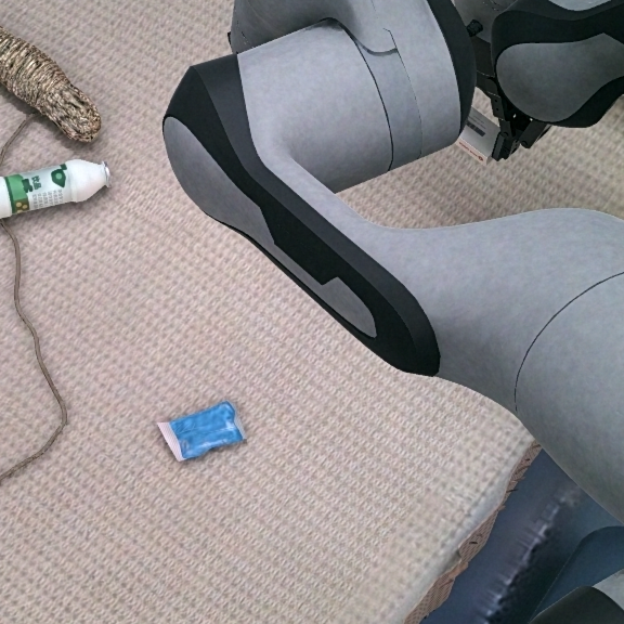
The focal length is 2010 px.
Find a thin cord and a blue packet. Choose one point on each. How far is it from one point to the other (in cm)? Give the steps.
Thin cord: pixel (23, 463), depth ≈ 169.9 cm
Blue packet: pixel (224, 418), depth ≈ 170.5 cm
Gap across the image ≈ 17.5 cm
Depth gap = 170.5 − 169.9 = 0.6 cm
Straight-line distance = √(gap across the image² + depth gap²) = √(17.5² + 0.6²) = 17.5 cm
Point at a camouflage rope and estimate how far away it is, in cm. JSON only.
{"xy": [49, 98], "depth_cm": 181.5}
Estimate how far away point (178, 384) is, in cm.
173.2
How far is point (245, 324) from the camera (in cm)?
175.4
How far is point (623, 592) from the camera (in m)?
0.93
